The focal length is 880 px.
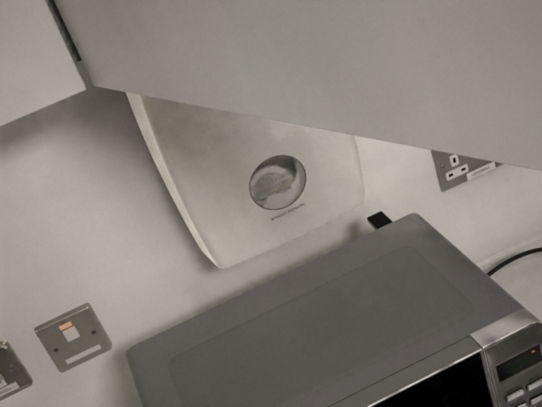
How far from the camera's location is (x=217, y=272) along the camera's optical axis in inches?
51.50

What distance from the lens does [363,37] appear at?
0.541 metres

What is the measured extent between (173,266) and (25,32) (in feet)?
1.804

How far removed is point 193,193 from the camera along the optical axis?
109.9 cm

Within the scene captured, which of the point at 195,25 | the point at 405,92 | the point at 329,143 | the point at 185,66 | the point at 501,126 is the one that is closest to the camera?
the point at 501,126

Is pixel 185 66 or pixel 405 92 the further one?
pixel 185 66

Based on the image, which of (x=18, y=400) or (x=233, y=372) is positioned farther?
(x=18, y=400)

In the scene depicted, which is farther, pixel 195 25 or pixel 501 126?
pixel 195 25

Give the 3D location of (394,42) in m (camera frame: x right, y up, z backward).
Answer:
(0.074, 0.096, -0.524)

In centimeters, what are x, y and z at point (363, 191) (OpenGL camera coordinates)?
(12.4, 1.6, -118.8)

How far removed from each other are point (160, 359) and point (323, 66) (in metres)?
0.613

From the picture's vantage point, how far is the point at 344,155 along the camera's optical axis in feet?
3.767

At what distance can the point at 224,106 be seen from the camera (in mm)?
698

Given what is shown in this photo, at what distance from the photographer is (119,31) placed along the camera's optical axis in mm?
744

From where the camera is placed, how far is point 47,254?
1.211m

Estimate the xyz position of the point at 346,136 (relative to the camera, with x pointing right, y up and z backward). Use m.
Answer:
(0.098, 0.087, -1.137)

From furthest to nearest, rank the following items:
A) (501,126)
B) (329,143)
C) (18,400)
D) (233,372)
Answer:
(18,400) > (329,143) > (233,372) > (501,126)

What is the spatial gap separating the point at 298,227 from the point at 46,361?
42.9 centimetres

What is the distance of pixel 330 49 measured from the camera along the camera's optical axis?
56.8cm

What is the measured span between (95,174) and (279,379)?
0.388 metres

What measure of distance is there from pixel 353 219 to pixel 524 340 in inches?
17.04

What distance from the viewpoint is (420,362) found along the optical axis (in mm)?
950

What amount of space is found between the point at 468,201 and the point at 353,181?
0.303 m
